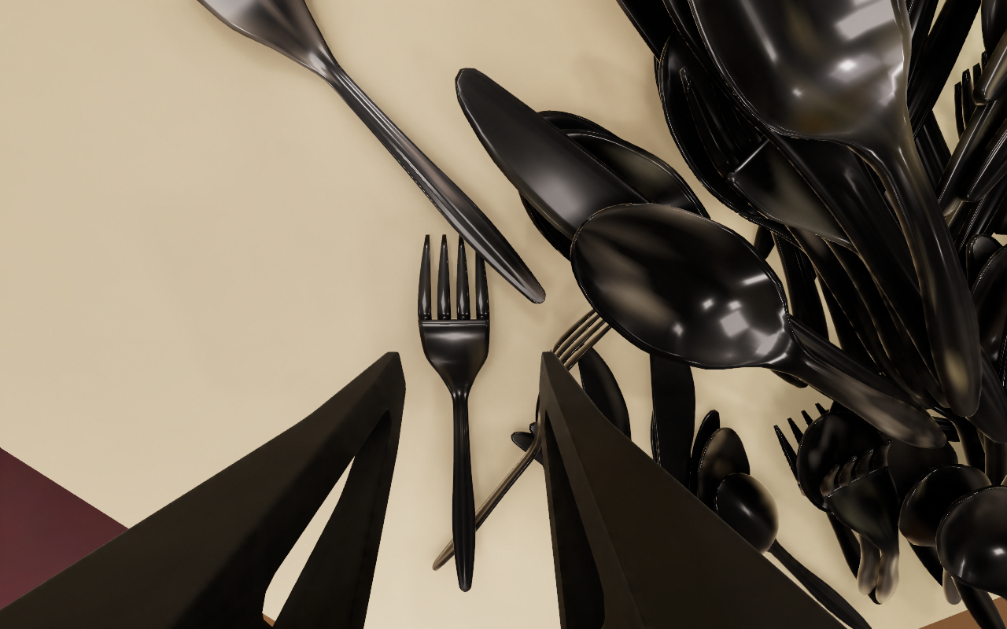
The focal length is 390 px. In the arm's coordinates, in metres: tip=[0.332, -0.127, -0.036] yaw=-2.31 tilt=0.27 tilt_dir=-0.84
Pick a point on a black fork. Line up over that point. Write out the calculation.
Black fork: at (465, 340)
Where the gripper would land: (475, 331)
Error right in the image ≈ -0.004 m
Error up in the image ≈ -0.003 m
Image right, in the arm's axes = (cos(yaw), sin(yaw)) = (cos(-2.31), sin(-2.31)) = (-0.674, -0.739)
Image up, in the arm's axes = (-sin(yaw), cos(yaw)) = (0.739, -0.674)
Move = error right × image right + error up × image up = -0.004 × (-0.674, -0.739) + (-0.003) × (0.739, -0.674) = (0.000, 0.005) m
New position = tip + move = (0.332, -0.127) + (0.000, 0.005) = (0.332, -0.122) m
Distance to move = √(0.000² + 0.005²) = 0.005 m
Lined up already (within 0.02 m)? 0.005 < 0.02, so yes
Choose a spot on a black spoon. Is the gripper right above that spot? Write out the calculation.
Black spoon: at (844, 76)
Where the gripper would land: (475, 331)
Error right in the image ≈ 0.070 m
Error up in the image ≈ 0.066 m
Image right, in the arm's axes = (cos(yaw), sin(yaw)) = (cos(-2.31), sin(-2.31)) = (-0.674, -0.739)
Image up, in the arm's axes = (-sin(yaw), cos(yaw)) = (0.739, -0.674)
Move = error right × image right + error up × image up = 0.070 × (-0.674, -0.739) + 0.066 × (0.739, -0.674) = (0.002, -0.096) m
New position = tip + move = (0.332, -0.127) + (0.002, -0.096) = (0.334, -0.223) m
Distance to move = √(0.002² + (-0.096)²) = 0.096 m
Lined up (within 0.02 m)? 0.096 ≥ 0.02, so no
